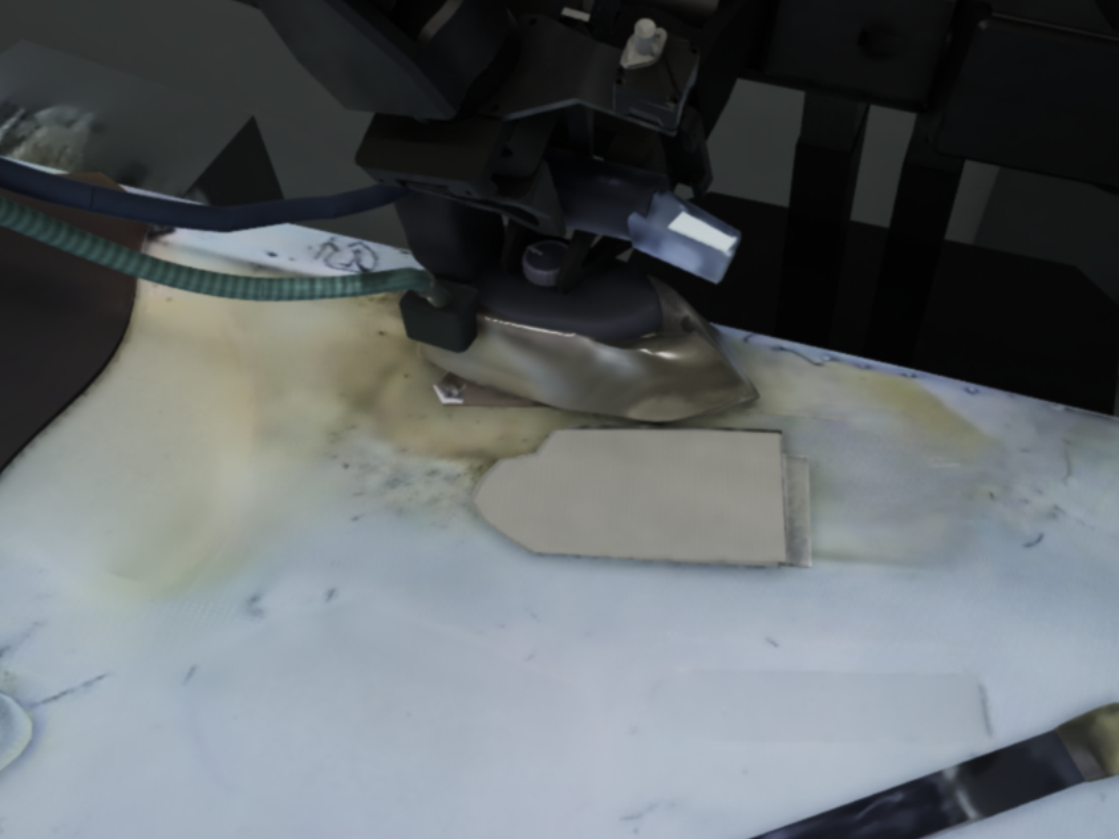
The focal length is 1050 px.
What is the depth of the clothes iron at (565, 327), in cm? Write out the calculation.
Physical size ~ 18.0 cm
Opposite edges: (428, 275), (755, 400)
Size in pixels = sqrt((755 - 428)**2 + (400 - 275)**2) = 350 px
Distance from the camera = focal length * physical size / size in pixels = 1050 * 18.0 / 350 = 54.0 cm
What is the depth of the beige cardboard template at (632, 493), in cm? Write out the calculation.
Physical size ~ 14.9 cm
Opposite edges: (479, 490), (782, 497)
Size in pixels = sqrt((782 - 479)**2 + (497 - 490)**2) = 303 px
Distance from the camera = focal length * physical size / size in pixels = 1050 * 14.9 / 303 = 51.6 cm
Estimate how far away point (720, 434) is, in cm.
53.8
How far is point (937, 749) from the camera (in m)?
0.438
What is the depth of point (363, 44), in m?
0.355
